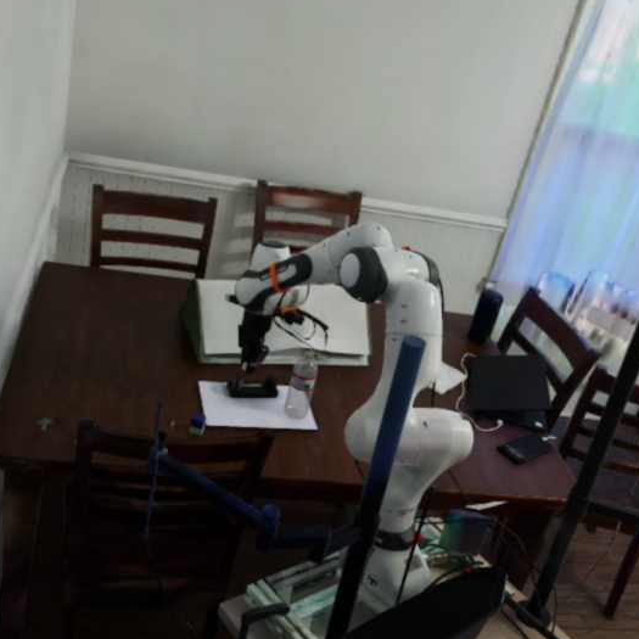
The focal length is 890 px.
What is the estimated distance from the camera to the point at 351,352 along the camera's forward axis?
2662 millimetres

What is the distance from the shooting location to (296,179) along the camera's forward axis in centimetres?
348.0

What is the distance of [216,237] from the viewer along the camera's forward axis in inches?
140.02

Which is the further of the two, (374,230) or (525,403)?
(525,403)

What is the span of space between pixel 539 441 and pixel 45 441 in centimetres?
134.5

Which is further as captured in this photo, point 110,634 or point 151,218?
point 151,218

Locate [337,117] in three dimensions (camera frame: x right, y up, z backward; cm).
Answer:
(7.0, 77.2, -337.5)

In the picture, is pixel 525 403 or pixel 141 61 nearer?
pixel 525 403

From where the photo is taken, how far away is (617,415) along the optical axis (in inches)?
65.23

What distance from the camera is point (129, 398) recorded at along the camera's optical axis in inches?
91.29

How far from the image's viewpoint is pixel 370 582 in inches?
70.21

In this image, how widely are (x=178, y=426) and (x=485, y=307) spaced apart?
1169 millimetres

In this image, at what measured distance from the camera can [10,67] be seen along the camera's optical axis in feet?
5.941

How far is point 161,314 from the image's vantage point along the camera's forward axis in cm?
272.8

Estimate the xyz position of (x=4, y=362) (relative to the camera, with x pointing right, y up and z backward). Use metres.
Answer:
(-0.819, -0.110, -2.313)

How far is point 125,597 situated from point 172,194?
1688mm

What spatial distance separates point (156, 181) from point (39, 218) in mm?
737
